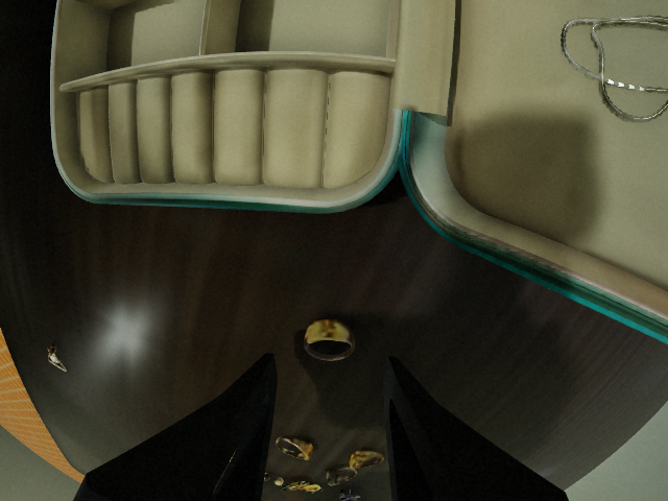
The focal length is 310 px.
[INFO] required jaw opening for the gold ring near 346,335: 19 mm
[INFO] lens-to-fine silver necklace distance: 32 mm
